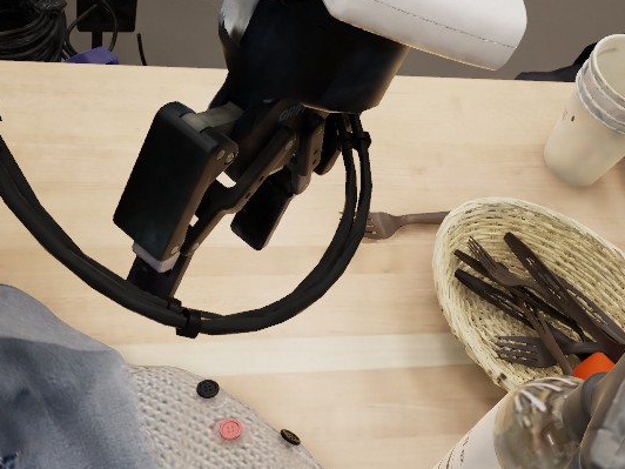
What's the distance between the dark utensil at column 470, row 261 and the spot at column 475, row 104 in centimeters? 20.0 cm
What's the distance between the spot at column 28, row 413 and the spot at column 5, row 169 in centimeters? 33.5 cm
What's the distance between the spot at column 357, row 241 and the spot at column 66, row 372 in centimeters? 28.7 cm
What's the distance between the spot at column 268, row 198 and the spot at column 249, row 300 in centimeters? 21.8 cm
Along the optical axis, what's the offset from the spot at column 5, row 169 to the spot at column 66, row 372 in centimeters? 31.7 cm
what depth is the dark utensil at column 470, row 261 at
Report lengths in centimeters. 66.9 cm
